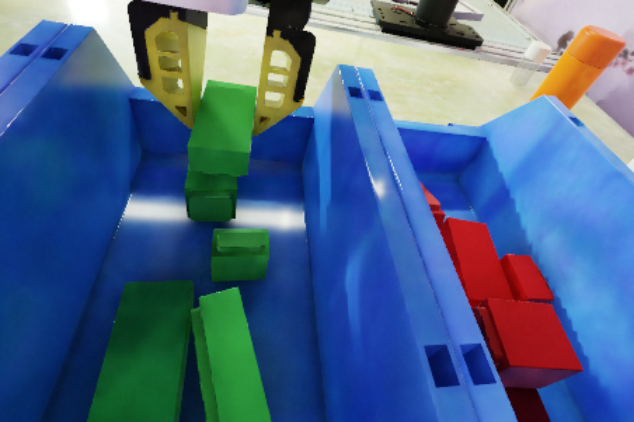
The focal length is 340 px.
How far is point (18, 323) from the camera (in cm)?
12.8
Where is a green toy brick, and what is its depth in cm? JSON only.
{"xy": [216, 154], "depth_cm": 18.5}
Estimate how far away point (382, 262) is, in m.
0.12
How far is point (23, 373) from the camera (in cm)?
13.2
